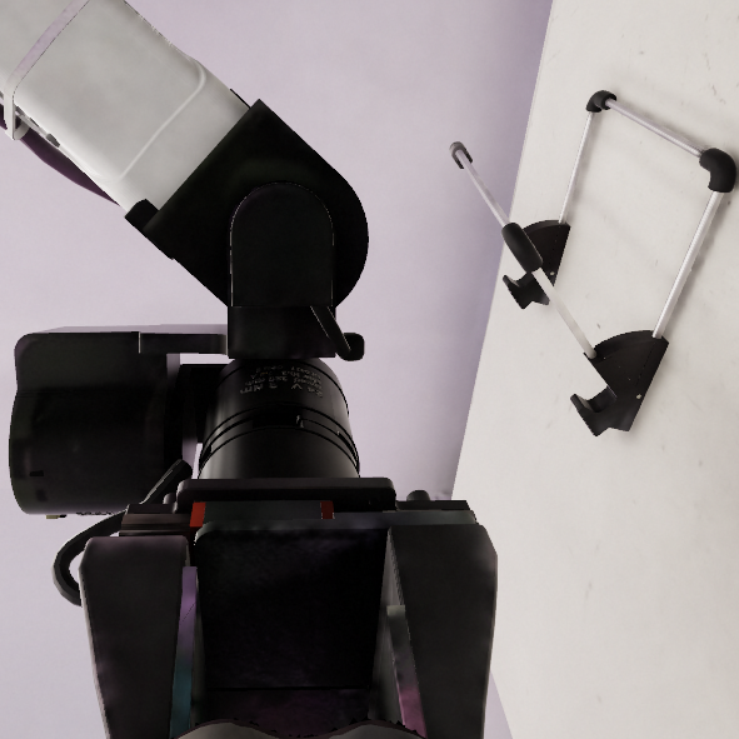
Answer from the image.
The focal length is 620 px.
the whiteboard stand at (640, 355) z distance from camera ... 393 mm.
the surface at (126, 290) z distance from camera ... 681 mm.
farther from viewpoint the surface at (176, 685) vs the surface at (221, 210) ... The surface at (221, 210).
